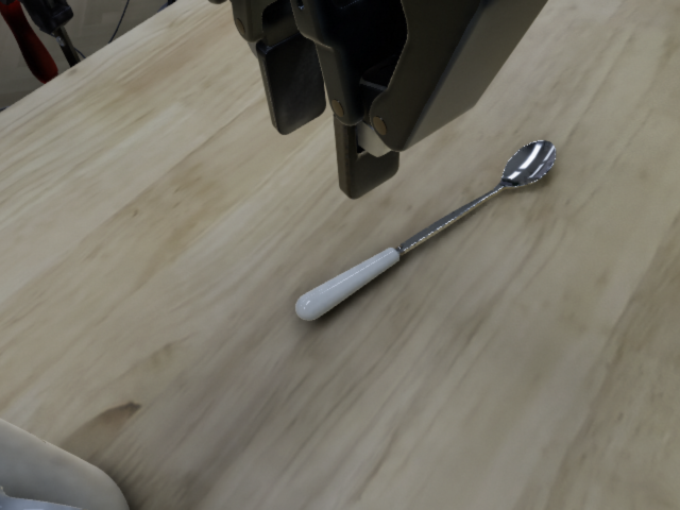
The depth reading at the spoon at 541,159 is 32.3cm.
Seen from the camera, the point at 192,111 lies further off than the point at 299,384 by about 11.4cm.
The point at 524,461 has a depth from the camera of 23.4cm.
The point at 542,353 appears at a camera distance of 26.2cm.
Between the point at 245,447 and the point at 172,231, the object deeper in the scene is the point at 172,231.
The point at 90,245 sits 30.9cm from the camera.
